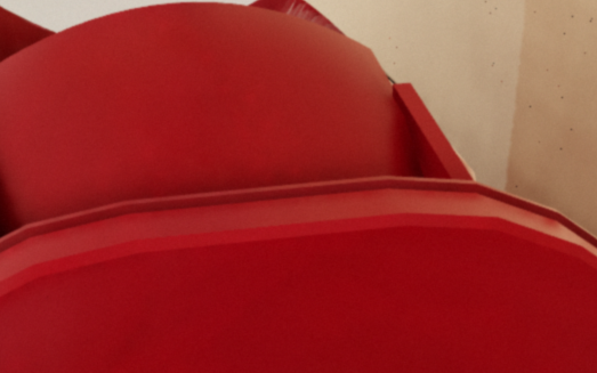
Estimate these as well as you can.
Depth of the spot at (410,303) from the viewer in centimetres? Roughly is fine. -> The spot at (410,303) lies at roughly 11 cm from the camera.
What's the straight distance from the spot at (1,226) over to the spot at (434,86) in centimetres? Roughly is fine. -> The real-world distance between the spot at (1,226) and the spot at (434,86) is approximately 9 cm.
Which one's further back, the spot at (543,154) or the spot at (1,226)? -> In terms of distance to the camera, between the spot at (543,154) and the spot at (1,226) the larger belongs to the spot at (543,154).
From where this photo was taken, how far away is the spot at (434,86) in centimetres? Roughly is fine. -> In this image, the depth of the spot at (434,86) is roughly 20 cm.
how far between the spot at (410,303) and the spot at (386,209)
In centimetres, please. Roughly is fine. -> Going straight from the spot at (410,303) to the spot at (386,209) covers 1 cm.
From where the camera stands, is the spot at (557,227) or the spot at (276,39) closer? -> Comparing the spot at (557,227) with the spot at (276,39), the nearer to the camera is the spot at (557,227).
